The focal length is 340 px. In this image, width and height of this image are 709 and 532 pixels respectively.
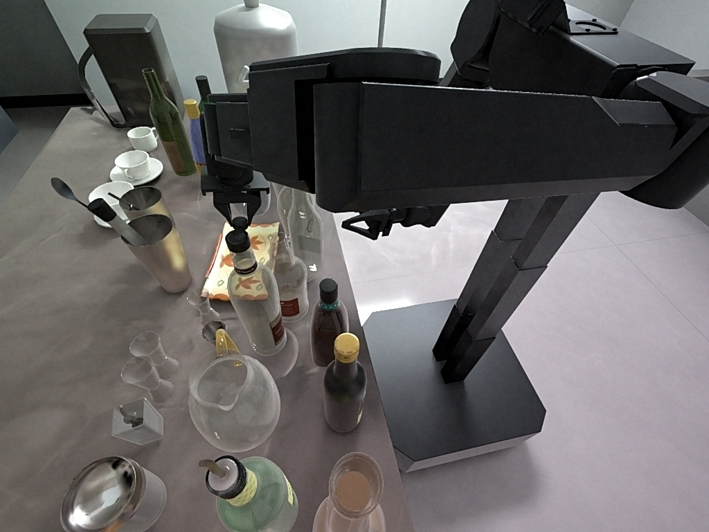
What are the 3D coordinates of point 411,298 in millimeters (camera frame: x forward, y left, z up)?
(1866, -316, -178)

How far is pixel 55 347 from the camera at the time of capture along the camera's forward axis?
0.67 meters

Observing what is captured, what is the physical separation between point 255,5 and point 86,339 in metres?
1.03

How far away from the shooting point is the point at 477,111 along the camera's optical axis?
0.23m

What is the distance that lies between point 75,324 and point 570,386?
186.9cm

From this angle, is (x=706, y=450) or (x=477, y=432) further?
(x=706, y=450)

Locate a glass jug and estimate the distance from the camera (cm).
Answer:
(247, 415), 48.2 cm

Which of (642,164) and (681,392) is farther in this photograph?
(681,392)

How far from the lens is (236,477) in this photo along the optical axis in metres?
0.28

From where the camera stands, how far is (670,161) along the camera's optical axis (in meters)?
0.34

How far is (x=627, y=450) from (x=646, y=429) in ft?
0.50

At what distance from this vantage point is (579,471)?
1351mm

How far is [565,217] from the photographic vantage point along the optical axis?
0.68 meters

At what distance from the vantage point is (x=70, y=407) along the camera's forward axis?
0.60 m

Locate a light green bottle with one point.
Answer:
[264, 494]

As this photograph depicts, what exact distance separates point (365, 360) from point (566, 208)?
491mm

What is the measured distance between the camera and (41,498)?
514mm

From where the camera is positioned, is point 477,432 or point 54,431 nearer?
point 54,431

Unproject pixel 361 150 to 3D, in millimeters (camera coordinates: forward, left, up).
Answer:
(215, -5, 74)

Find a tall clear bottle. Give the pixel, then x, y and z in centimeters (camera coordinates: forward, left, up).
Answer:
(263, 330), at (60.1, 16.2, -11.5)
